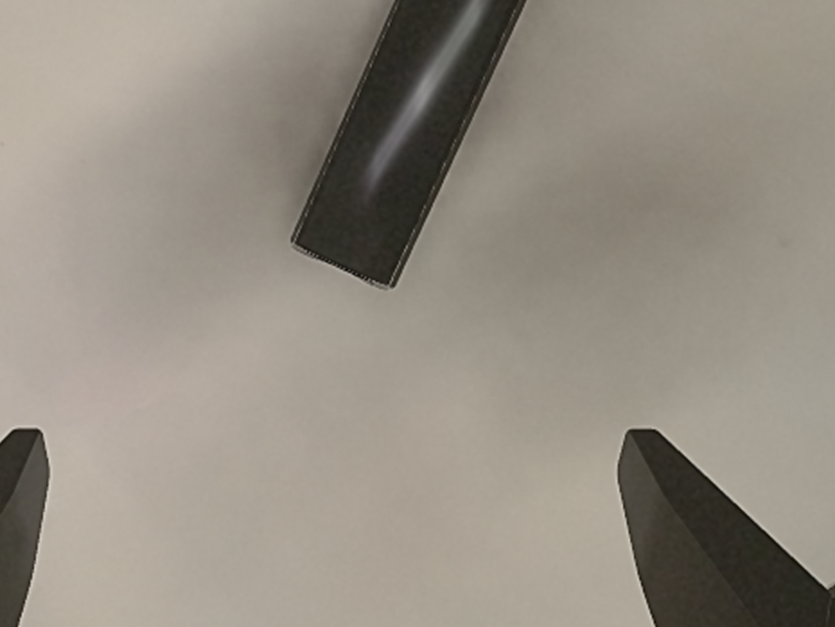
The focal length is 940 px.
how far to the black stapler seen at column 404, row 70 from the fingertips
[millimeters]

138 mm

Approach-axis distance from fingertips to point column 334, row 451, please. [millimeters]

121 mm

lateral delta fingertips to point column 334, row 451
[millimeters]

6 mm right

